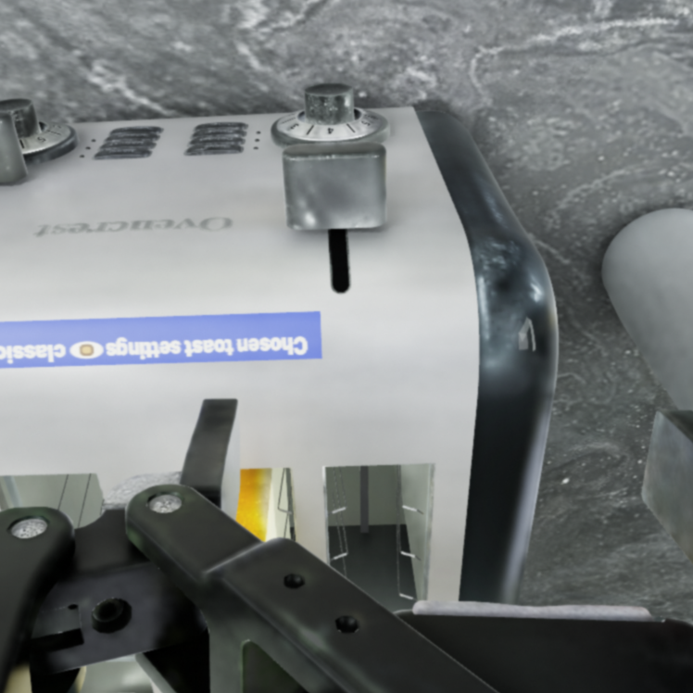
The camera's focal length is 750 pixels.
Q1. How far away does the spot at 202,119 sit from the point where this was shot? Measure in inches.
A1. 13.9

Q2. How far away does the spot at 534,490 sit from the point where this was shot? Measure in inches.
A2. 10.9

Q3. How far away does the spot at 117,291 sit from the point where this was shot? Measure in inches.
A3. 9.0

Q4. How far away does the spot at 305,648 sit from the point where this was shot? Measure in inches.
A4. 3.2

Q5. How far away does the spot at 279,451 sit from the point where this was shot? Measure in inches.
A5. 9.8

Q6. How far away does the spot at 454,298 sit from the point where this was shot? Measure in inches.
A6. 9.1

